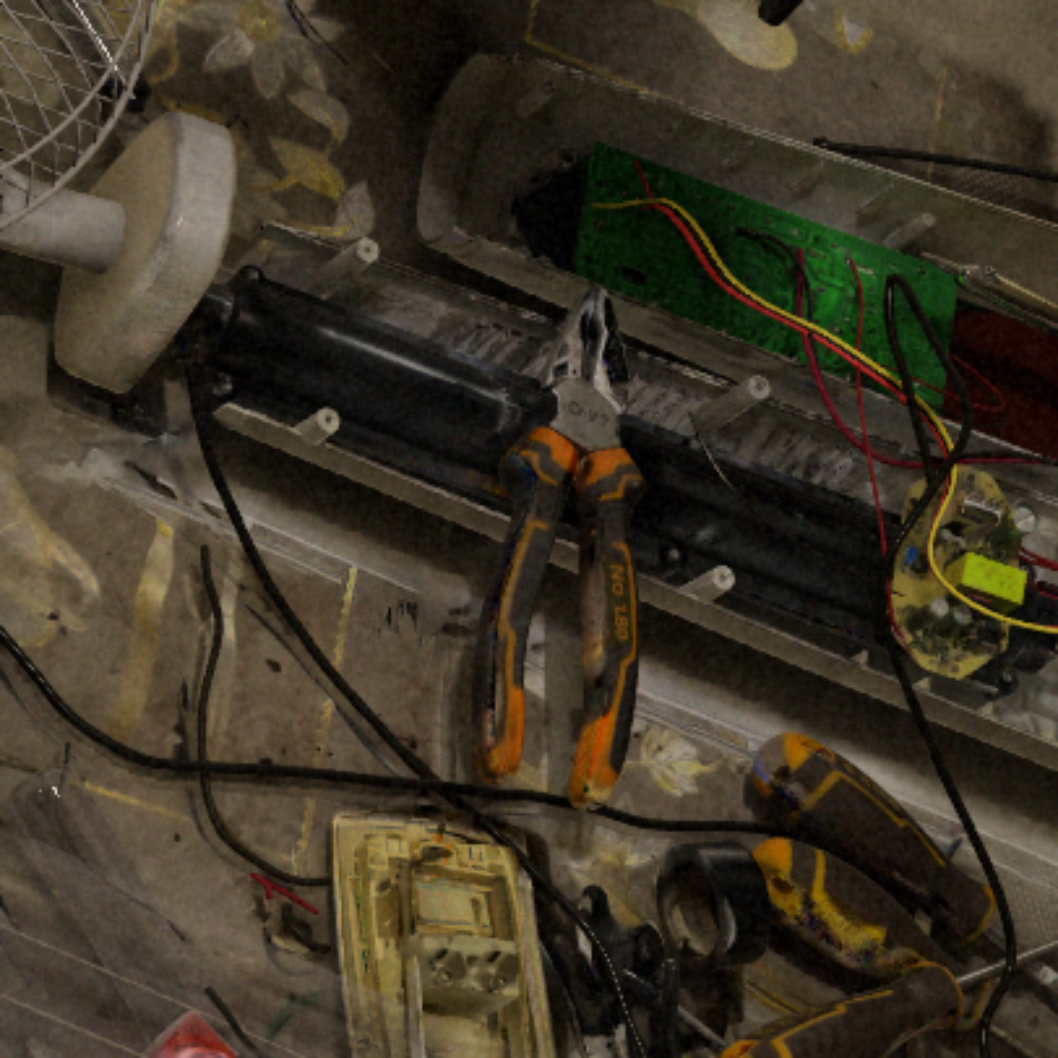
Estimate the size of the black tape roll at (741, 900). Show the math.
Real span ≈ 4.4 cm
Edge pixels: (714, 839), (714, 972)
Span in pixels = 972 − 839 = 133 px
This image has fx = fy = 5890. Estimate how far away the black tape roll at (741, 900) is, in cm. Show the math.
Depth = focal length × real span / span in pixels = 5890 × 4.4 / 133 = 194.9 cm
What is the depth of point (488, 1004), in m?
1.899
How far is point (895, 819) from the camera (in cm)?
199.4
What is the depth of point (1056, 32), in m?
2.197
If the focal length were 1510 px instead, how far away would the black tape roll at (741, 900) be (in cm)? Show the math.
Depth = focal length × real span / span in pixels = 1510 × 4.4 / 133 = 50.0 cm
